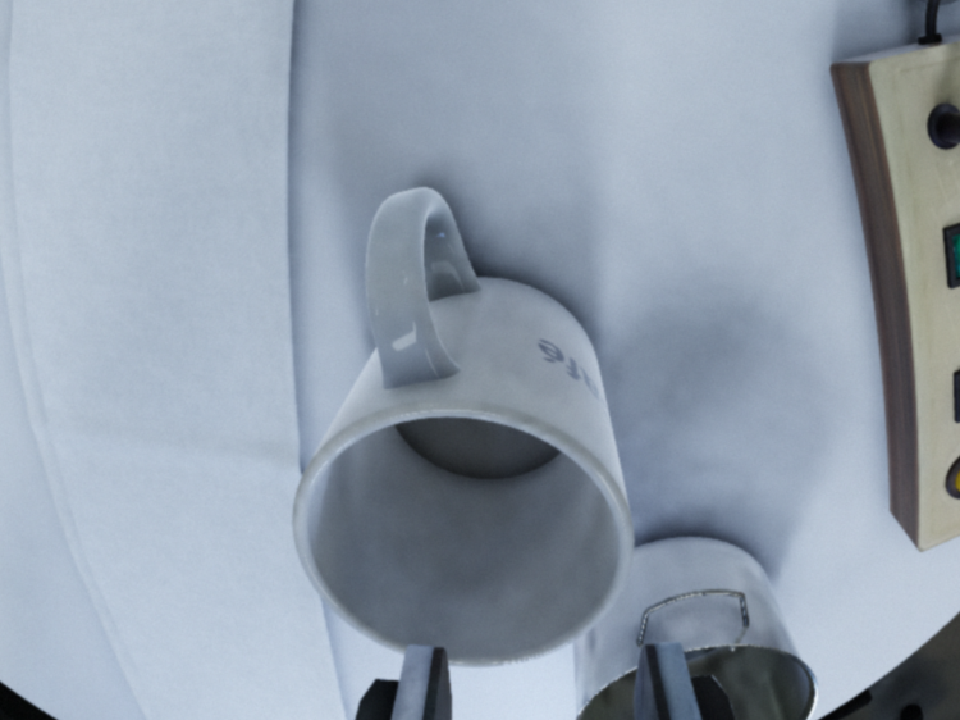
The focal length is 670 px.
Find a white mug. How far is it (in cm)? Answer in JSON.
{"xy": [517, 516], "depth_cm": 21.9}
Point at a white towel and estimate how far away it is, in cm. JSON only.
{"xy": [173, 160], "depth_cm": 21.1}
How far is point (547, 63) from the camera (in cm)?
20.5
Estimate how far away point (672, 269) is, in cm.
22.6
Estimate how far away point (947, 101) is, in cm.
17.6
